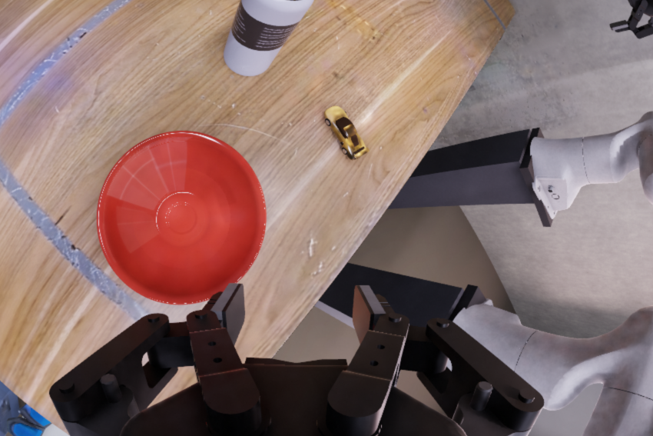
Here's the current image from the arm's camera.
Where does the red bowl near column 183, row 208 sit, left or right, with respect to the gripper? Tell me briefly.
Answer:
Looks like left.
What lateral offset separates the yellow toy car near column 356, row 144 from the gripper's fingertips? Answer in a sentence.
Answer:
I'd say 7 cm to the right.
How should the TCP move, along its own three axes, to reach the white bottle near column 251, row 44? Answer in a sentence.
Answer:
Shift 5 cm to the left, 20 cm up and 15 cm forward.
